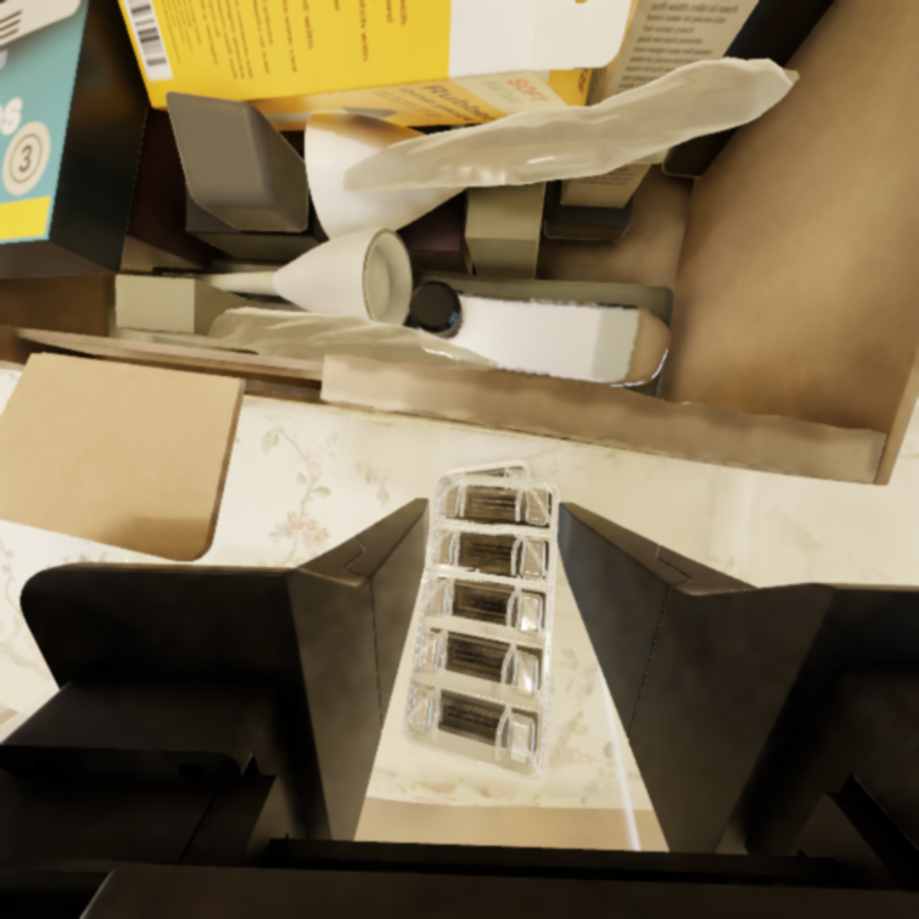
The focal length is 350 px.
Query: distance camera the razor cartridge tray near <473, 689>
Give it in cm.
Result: About 9.5 cm
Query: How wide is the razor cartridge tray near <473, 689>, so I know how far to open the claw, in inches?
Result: About 1.5 in
